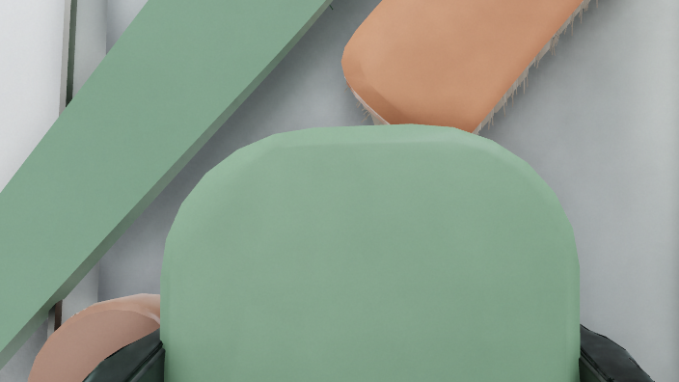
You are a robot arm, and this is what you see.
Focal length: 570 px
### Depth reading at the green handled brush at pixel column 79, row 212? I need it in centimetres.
13.5 cm

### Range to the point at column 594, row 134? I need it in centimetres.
14.6 cm

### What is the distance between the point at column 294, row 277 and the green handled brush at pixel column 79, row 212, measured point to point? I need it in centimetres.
6.5 cm

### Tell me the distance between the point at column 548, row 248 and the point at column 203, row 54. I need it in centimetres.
8.8 cm

